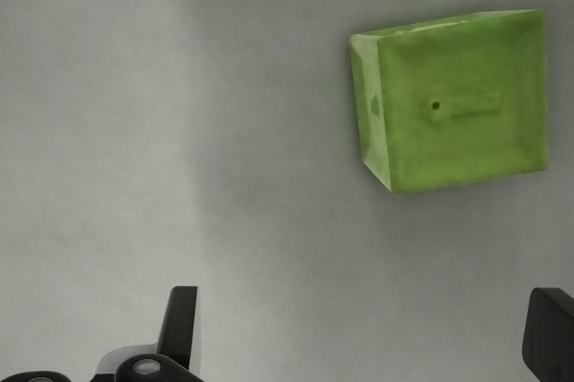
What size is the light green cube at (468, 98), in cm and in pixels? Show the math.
True span ~ 7.3 cm
Edge pixels: (357, 116), (546, 86)
Apparent span = sqrt((546 - 357)**2 + (116 - 86)**2) = 191 px
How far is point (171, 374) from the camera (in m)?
0.109
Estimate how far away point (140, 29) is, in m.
0.248
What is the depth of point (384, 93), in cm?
20.3
